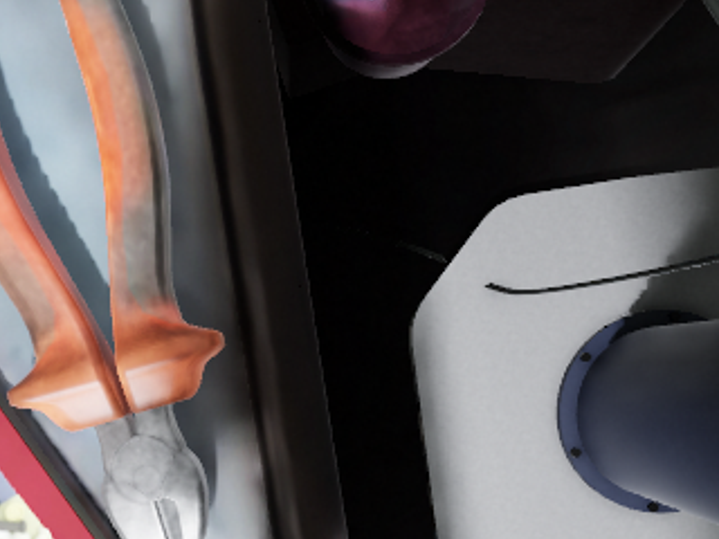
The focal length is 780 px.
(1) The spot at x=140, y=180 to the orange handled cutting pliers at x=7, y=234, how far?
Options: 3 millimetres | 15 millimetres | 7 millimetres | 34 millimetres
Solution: 34 millimetres
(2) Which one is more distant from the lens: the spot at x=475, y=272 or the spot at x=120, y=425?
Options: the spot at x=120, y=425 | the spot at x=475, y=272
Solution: the spot at x=475, y=272
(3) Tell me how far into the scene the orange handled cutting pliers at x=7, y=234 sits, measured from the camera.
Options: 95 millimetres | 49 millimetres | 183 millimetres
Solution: 183 millimetres
